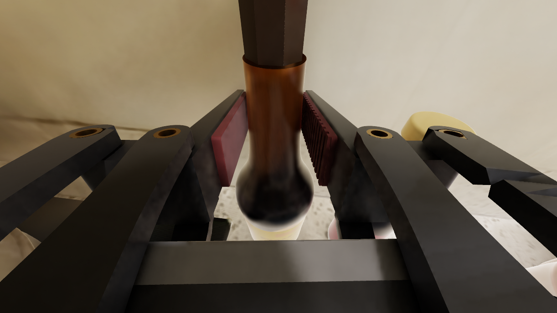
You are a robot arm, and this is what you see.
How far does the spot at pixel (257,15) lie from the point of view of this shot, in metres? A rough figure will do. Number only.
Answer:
0.06
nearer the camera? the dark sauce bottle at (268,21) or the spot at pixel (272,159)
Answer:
dark sauce bottle at (268,21)
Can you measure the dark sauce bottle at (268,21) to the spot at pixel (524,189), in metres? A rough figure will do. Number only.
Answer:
0.08
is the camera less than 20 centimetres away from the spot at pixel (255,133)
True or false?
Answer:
true
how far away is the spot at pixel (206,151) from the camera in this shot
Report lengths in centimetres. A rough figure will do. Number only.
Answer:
5
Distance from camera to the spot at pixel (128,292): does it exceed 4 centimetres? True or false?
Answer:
false
